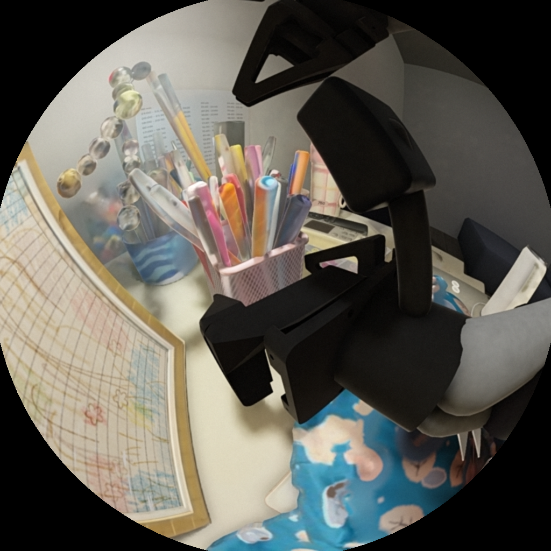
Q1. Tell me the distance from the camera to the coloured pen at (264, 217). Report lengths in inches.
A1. around 3.8 in

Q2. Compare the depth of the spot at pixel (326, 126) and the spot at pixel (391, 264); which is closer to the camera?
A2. the spot at pixel (326, 126)

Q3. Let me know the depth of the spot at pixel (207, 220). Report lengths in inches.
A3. around 4.1 in

